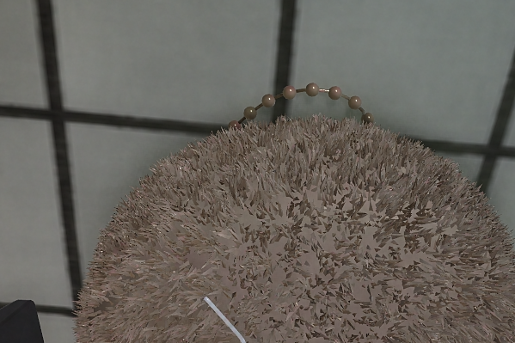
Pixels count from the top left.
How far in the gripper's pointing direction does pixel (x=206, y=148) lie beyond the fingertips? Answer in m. Approx. 0.007 m.
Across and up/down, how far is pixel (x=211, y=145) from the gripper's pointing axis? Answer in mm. 12 mm to the left, then 33 mm up.
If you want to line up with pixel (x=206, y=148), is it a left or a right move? Left.
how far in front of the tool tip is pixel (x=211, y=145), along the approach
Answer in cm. Approx. 0.8 cm.
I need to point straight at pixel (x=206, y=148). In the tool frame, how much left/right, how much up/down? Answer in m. 0.012 m to the left, then 0.033 m up.
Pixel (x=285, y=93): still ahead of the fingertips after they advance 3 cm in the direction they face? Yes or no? No.
